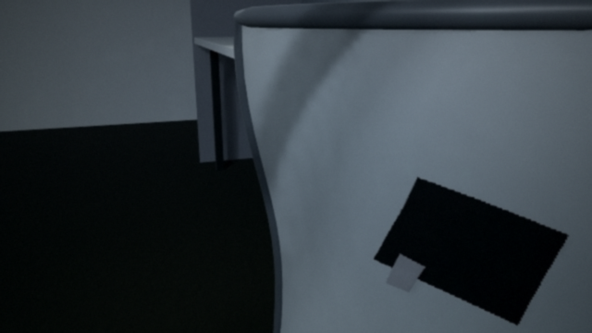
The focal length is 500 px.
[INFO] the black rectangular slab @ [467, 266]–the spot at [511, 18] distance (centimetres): 21.5
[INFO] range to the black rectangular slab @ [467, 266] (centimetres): 43.4
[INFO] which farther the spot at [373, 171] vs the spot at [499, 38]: spot at [373, 171]
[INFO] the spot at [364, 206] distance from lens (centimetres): 47.8
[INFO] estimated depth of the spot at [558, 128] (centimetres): 33.9
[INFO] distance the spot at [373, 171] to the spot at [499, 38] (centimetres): 15.8
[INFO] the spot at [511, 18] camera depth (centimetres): 32.3
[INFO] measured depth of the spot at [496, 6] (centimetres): 32.7
